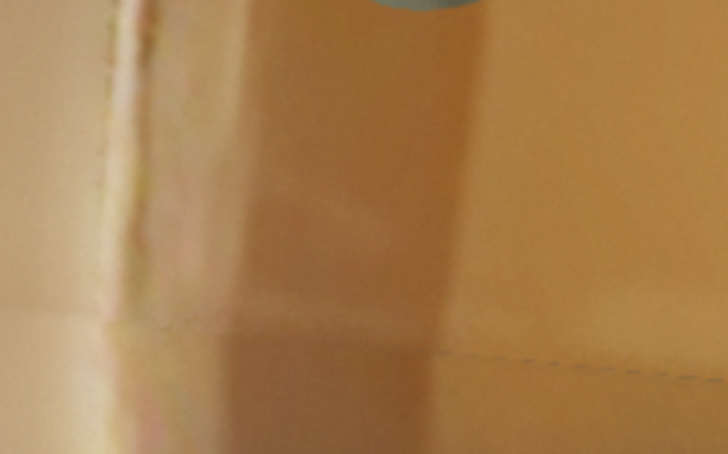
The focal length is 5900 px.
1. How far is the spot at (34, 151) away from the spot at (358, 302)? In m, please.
Roughly 0.08 metres
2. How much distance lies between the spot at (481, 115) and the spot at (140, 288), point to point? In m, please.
Roughly 0.08 metres
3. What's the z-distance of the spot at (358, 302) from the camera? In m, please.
Roughly 1.25 metres
